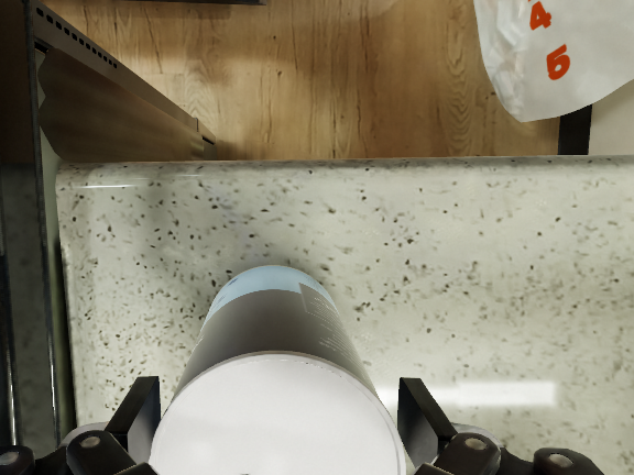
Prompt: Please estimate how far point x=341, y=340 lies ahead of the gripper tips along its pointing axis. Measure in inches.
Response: 0.4 in

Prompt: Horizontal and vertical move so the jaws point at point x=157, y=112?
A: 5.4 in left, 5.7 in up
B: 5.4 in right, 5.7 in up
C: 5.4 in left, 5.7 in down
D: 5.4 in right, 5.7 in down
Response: A: 5.4 in left, 5.7 in up

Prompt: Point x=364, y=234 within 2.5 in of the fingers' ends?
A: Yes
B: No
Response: B: No

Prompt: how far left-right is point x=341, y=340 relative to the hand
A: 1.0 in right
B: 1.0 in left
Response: A: 1.0 in right

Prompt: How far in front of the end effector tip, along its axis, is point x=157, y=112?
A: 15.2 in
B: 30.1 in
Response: A: 15.2 in

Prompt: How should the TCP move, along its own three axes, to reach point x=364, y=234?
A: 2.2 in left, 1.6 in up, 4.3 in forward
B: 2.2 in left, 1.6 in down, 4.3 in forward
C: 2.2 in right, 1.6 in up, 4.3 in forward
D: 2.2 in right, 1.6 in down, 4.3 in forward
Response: C: 2.2 in right, 1.6 in up, 4.3 in forward

